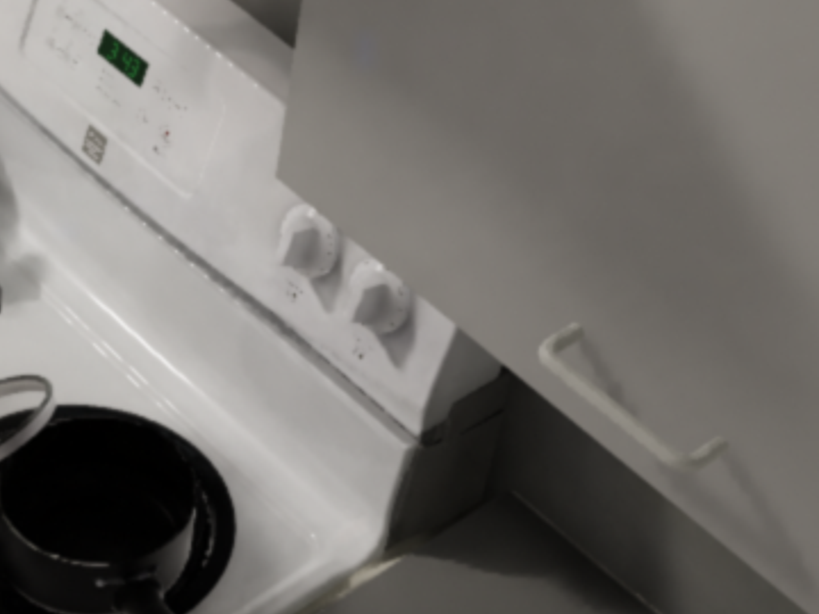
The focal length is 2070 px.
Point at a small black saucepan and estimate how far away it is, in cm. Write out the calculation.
Pixel: (80, 505)
Endpoints: (7, 578), (188, 555)
Apparent size = √((188 − 7)² + (578 − 555)²) = 182 px
Physical size ≈ 12.9 cm
Depth = focal length × physical size ÷ apparent size = 2070 × 12.9 ÷ 182 = 146.7 cm
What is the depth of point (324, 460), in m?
1.607
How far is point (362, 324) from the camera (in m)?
1.510
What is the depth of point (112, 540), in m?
1.536
